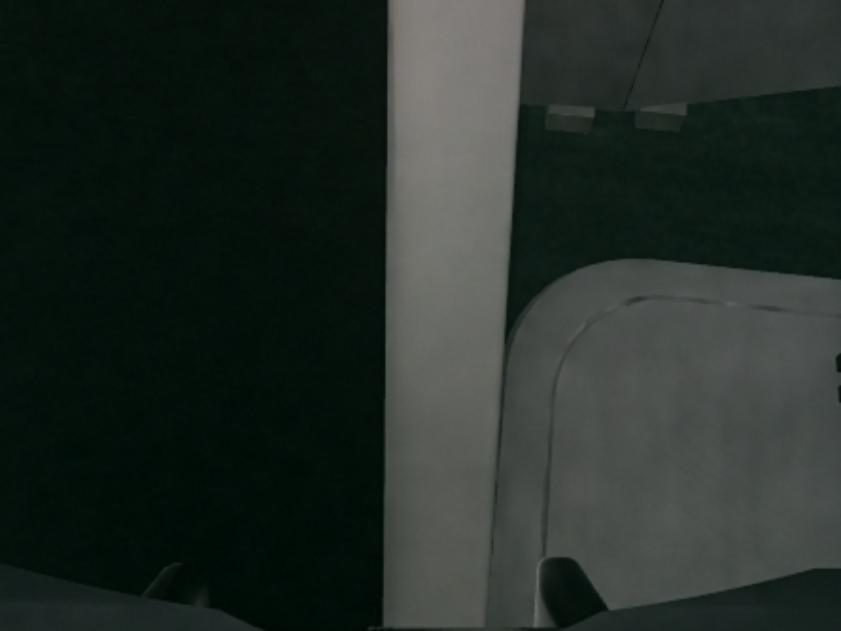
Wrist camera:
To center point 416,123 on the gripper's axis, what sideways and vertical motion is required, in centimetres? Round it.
In the gripper's frame, pointing the fingers straight at point 416,123 calls for a shift of 1 cm to the right and 5 cm up.
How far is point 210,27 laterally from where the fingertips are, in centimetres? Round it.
The sideways correction needed to align the end effector with point 210,27 is 4 cm to the left.
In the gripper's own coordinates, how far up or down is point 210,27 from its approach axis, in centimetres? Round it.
The up/down move of the end effector in its own frame that lines it up with point 210,27 is 7 cm up.
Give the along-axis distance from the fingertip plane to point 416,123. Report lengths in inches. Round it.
Along the tool axis, point 416,123 sits beyond the tool tip by 3 in.
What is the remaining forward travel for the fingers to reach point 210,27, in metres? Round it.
The along-axis distance from the fingertips to point 210,27 works out to 0.09 m.
